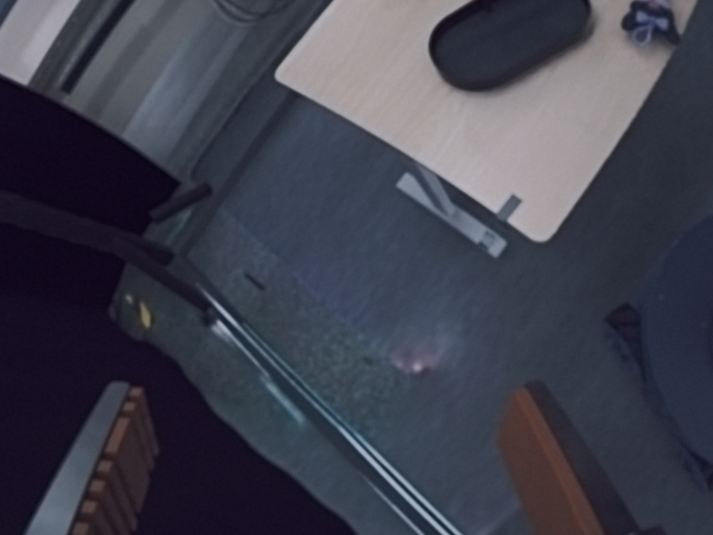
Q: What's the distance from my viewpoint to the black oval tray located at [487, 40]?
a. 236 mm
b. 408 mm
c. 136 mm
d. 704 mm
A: d.
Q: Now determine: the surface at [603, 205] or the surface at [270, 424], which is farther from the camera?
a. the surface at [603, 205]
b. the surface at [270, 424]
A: b.
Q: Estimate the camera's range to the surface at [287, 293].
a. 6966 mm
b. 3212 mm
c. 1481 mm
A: c.
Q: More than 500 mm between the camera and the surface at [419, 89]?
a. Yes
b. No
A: a.
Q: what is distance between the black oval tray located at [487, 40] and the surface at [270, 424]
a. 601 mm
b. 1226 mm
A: b.
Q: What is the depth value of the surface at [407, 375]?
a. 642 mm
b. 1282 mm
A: b.
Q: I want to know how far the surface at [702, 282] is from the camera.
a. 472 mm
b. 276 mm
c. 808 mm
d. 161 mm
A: c.
